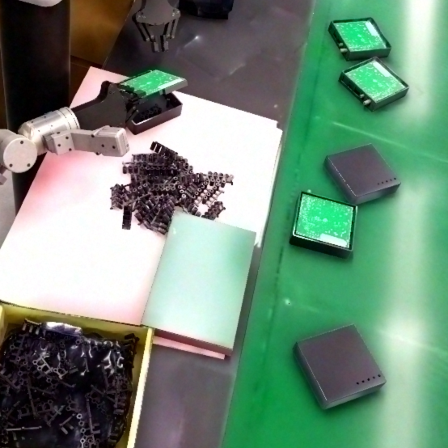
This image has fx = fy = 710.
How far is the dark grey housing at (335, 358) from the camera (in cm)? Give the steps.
True size ~ 11.3 cm
Edges: (322, 333), (355, 397)
Size in the image = sqrt((355 - 322)**2 + (397 - 333)**2) = 72 px
Distance from the camera = focal length * true size / size in the image = 710 * 11.3 / 72 = 111.4 cm
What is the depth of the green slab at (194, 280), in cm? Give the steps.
True size ~ 14.3 cm
Edges: (156, 270), (244, 294)
Size in the image = sqrt((244 - 156)**2 + (294 - 270)**2) = 91 px
Distance from the camera = focal length * true size / size in the image = 710 * 14.3 / 91 = 111.6 cm
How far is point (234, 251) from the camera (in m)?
1.167
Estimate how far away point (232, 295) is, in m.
1.117
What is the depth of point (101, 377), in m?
0.980
